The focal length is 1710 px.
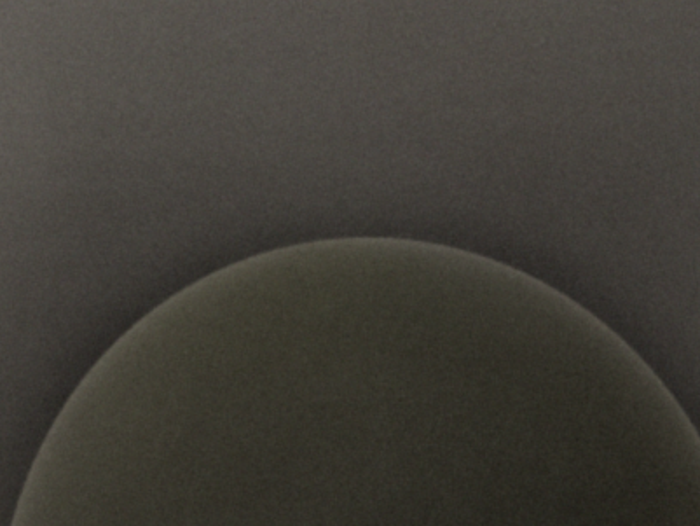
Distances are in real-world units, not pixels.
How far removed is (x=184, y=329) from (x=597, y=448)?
0.025 meters

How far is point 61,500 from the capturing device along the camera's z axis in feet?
0.321

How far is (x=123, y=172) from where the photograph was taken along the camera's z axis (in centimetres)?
13.5

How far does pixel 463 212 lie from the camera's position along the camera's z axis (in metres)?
0.137

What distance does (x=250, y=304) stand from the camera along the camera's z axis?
99mm

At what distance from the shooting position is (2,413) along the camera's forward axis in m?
0.133

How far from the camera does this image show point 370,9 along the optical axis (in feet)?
0.451

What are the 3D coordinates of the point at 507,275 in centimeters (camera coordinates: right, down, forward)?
(0.9, 0.1, 10.5)

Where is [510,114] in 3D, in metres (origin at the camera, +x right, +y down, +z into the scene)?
(0.013, -0.012, 0.138)

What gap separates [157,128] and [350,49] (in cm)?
1.7

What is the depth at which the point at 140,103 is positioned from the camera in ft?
0.444

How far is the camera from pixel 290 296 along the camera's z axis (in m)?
0.099

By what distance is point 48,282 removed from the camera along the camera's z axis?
0.440 ft

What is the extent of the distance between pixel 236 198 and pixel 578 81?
0.095 feet

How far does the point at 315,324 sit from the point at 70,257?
0.043 m

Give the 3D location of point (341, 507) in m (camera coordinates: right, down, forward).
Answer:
(-0.001, 0.013, 0.089)
